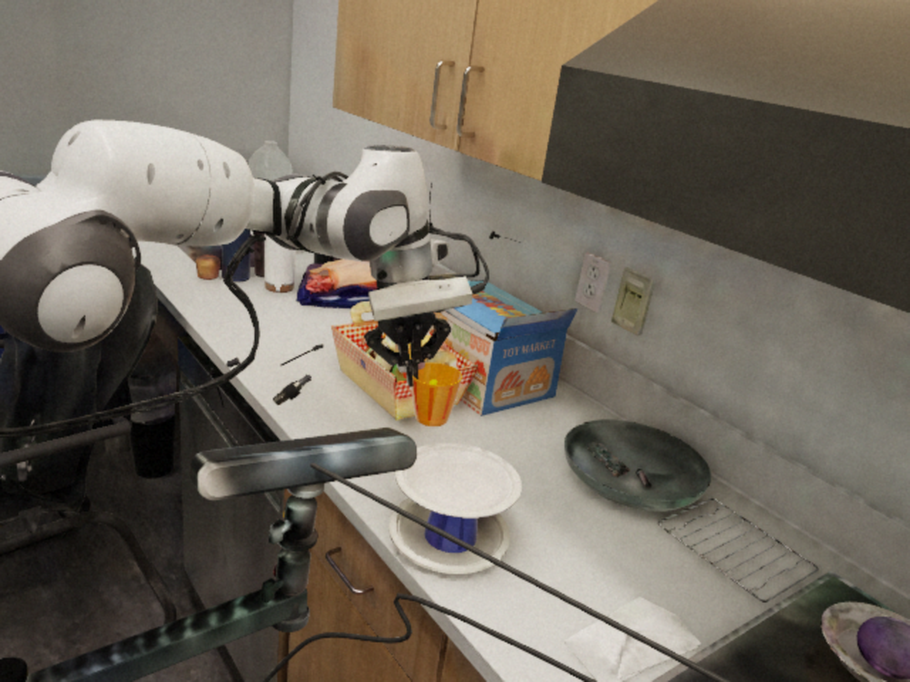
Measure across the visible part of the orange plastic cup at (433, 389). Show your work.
Actual span ≈ 10.2 cm
Opposite edges: (424, 424), (441, 363)
Span in pixels = √((441 − 424)² + (424 − 363)²) = 63 px
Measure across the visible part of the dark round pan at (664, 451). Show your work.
Actual span ≈ 25.4 cm
Opposite edges: (564, 445), (707, 486)
Span in pixels = √((707 − 564)² + (486 − 445)²) = 149 px
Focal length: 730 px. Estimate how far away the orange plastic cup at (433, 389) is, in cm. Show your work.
Depth = focal length × actual span ÷ span in pixels = 730 × 10.2 ÷ 63 = 118.2 cm
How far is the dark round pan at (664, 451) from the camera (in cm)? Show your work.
Depth = focal length × actual span ÷ span in pixels = 730 × 25.4 ÷ 149 = 124.4 cm
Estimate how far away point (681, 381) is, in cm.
138.4
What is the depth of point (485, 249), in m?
1.793
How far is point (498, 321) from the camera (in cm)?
142.6
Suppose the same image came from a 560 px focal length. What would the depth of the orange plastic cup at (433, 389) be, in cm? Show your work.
Depth = focal length × actual span ÷ span in pixels = 560 × 10.2 ÷ 63 = 90.7 cm
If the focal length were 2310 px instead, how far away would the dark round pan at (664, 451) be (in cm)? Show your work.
Depth = focal length × actual span ÷ span in pixels = 2310 × 25.4 ÷ 149 = 393.8 cm
